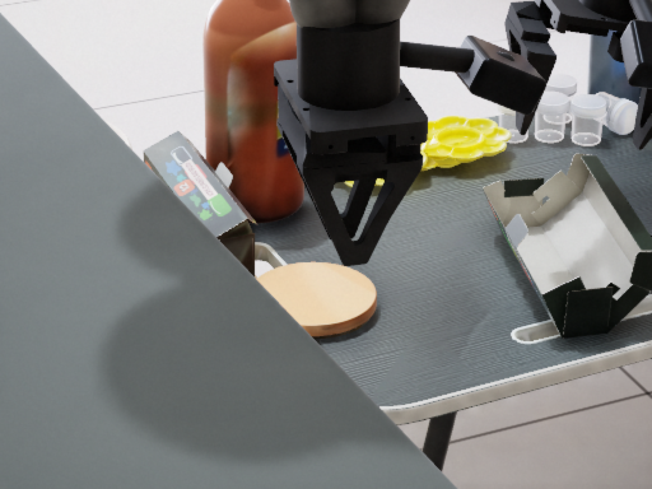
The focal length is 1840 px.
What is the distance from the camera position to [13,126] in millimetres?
776

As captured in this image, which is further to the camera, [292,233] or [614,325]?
[292,233]

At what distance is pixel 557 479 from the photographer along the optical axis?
1.544 metres

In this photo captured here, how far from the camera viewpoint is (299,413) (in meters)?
0.583

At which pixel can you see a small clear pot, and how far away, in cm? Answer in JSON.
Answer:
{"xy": [554, 134], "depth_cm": 153.1}

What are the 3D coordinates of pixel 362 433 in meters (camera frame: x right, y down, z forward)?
(0.011, 0.059, 0.573)

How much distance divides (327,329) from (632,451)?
43.5 centimetres

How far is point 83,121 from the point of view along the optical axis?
78.0 cm

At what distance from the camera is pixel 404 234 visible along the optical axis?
1393mm

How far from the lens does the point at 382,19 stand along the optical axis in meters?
0.981

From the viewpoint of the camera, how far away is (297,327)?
0.630 meters

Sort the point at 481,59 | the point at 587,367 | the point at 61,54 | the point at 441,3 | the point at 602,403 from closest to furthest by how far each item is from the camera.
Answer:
the point at 481,59 → the point at 587,367 → the point at 602,403 → the point at 61,54 → the point at 441,3

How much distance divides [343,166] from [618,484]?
0.639m

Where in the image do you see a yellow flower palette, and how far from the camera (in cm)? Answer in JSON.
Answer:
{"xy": [451, 139], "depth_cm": 152.0}

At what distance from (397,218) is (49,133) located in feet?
2.198

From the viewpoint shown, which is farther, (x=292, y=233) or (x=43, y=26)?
(x=43, y=26)

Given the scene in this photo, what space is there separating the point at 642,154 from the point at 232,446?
1.002 metres

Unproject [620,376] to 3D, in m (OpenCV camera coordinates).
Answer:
(0.271, 0.121, 1.685)

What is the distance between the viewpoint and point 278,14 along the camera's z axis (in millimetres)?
1342
